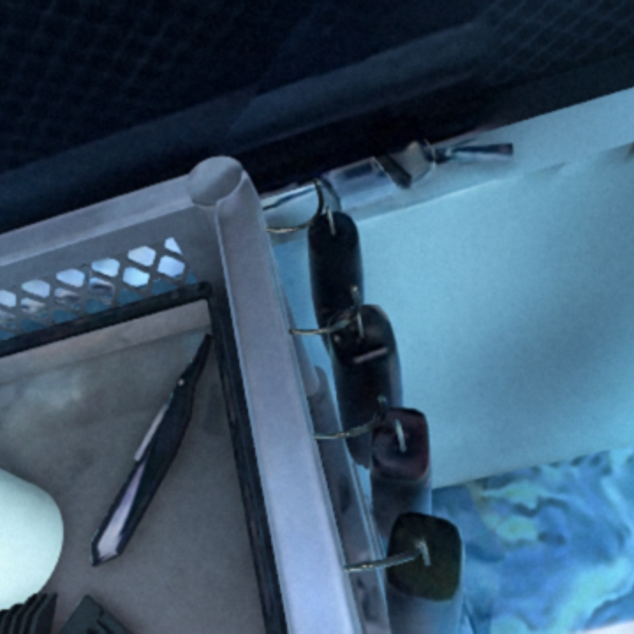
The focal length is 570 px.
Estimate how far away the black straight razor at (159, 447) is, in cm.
31.5
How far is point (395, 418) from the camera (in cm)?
24.4
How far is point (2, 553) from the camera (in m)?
0.280
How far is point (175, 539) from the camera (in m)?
0.313
